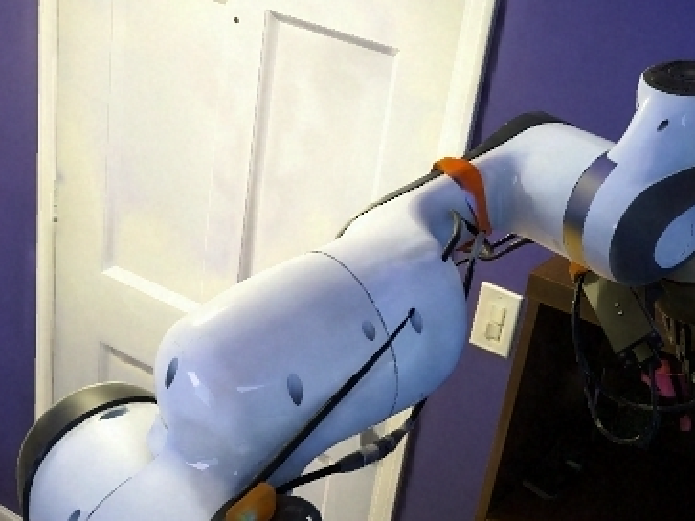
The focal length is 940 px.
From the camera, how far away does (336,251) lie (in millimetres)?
546

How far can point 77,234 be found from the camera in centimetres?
222.1

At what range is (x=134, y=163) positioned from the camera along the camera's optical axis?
208.4 cm

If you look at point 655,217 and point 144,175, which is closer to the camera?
point 655,217

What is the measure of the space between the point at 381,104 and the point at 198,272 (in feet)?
2.021

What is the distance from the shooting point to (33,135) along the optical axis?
222.0 centimetres

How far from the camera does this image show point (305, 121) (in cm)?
179.7

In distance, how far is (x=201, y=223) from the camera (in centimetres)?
202.0

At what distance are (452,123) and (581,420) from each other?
538 millimetres

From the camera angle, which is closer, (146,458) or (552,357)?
(146,458)

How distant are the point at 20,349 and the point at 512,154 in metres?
2.022

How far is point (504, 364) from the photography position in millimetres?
1674

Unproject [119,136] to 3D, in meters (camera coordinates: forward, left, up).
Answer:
(2.085, 0.484, 0.264)

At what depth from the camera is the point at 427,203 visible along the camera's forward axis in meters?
0.658

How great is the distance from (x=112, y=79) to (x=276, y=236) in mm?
492

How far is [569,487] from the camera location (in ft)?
4.488

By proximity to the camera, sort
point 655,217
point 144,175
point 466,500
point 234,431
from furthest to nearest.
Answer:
point 144,175, point 466,500, point 655,217, point 234,431

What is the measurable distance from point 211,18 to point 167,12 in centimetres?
11.3

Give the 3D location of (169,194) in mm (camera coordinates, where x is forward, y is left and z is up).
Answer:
(2051, 374, 140)

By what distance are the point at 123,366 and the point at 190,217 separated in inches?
18.51

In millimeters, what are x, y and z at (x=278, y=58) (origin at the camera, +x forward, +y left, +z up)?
(1793, 127, 379)

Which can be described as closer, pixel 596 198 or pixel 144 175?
pixel 596 198

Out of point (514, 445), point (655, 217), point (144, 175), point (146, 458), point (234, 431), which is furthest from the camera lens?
point (144, 175)
